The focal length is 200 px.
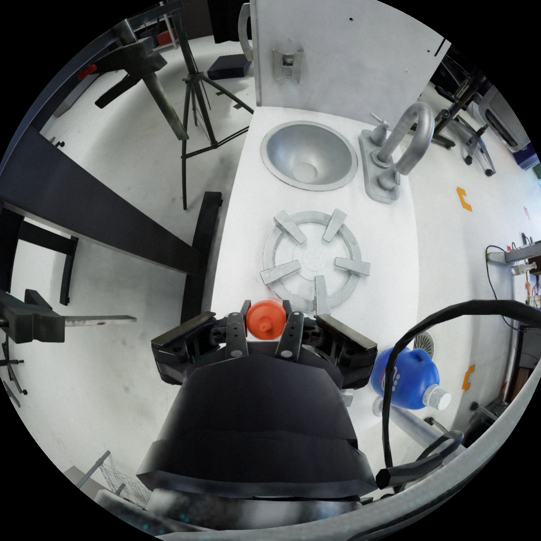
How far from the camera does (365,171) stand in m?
0.27

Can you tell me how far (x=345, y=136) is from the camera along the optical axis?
0.29m

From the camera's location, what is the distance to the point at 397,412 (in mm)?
176

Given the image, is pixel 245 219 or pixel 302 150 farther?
pixel 302 150

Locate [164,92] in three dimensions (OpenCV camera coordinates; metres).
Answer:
(-0.126, -0.211, 0.146)

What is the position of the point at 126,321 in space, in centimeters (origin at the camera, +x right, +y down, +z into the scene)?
(-16.0, 5.6, 17.7)

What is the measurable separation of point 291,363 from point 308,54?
0.39 m

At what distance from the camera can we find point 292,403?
45 millimetres

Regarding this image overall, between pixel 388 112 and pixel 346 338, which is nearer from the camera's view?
pixel 346 338

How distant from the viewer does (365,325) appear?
243 millimetres

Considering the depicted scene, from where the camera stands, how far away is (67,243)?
65.0 centimetres

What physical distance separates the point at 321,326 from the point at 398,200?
271 mm

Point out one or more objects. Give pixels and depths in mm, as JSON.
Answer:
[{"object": "office chair", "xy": [468, 160], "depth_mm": 805}, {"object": "gray sink bowl", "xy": [326, 159], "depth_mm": 335}, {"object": "gray faucet spout", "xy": [422, 143], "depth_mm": 132}, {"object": "faucet handle", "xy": [388, 174], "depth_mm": 230}]

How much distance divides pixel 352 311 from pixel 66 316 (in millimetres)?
318

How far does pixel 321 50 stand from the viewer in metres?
0.17

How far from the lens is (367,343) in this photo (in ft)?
0.33

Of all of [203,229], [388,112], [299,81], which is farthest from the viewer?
[203,229]

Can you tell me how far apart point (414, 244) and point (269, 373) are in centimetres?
31.7
